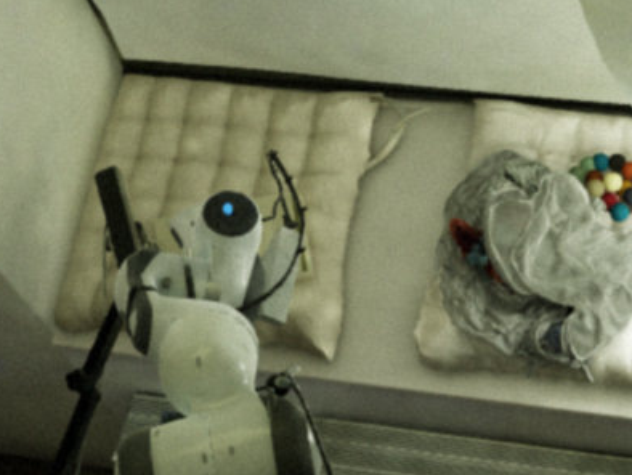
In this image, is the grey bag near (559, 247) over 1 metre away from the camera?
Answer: Yes.
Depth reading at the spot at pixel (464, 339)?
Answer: 2.45 metres.
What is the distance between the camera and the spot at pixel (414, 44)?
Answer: 2.53 metres.
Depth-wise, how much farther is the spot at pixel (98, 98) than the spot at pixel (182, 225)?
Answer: 0.44 metres.
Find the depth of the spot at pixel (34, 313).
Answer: 2.57 metres.
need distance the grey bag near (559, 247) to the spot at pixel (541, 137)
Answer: 0.23 metres.
